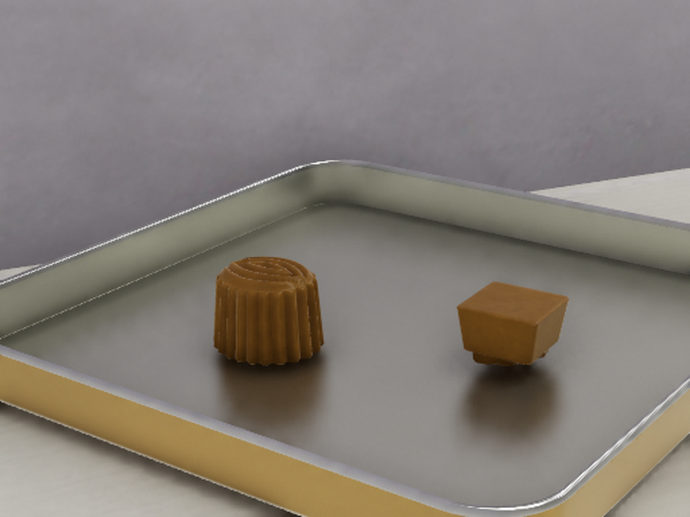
is the round caramel brown chocolate at pixel (268, 313) over 7 cm wide
(Y/N)

N

Find the true width of the small caramel square chocolate at pixel (518, 337). Give it in cm.

2.8

What is the depth value of the round caramel brown chocolate at pixel (268, 313) (cm)?

34.6

The small caramel square chocolate at pixel (518, 337) — depth (cm)?

33.6

